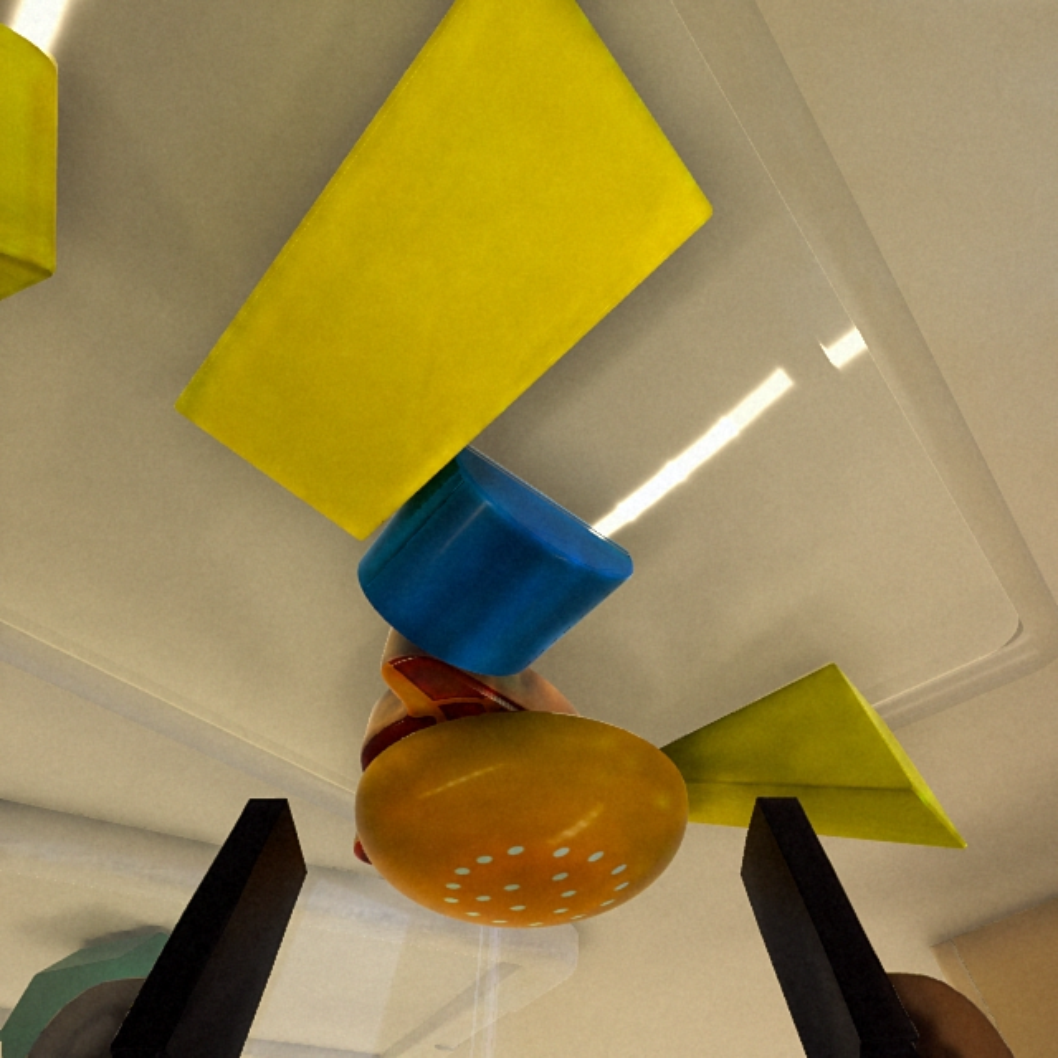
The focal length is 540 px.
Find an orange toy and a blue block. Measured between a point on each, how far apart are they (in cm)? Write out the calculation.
Orange toy: pixel (513, 797), depth: about 9.5 cm
Blue block: pixel (491, 546), depth: about 7.8 cm
Offset across the image: about 4.5 cm
Depth offset = 9.5 - 7.8 = 1.7 cm
Straight-line distance = sqrt(offset across the image^2 + depth offset^2) = sqrt(4.5^2 + 1.7^2) = 4.8 cm
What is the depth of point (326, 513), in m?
0.07
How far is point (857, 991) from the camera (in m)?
0.07
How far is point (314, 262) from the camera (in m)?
0.06
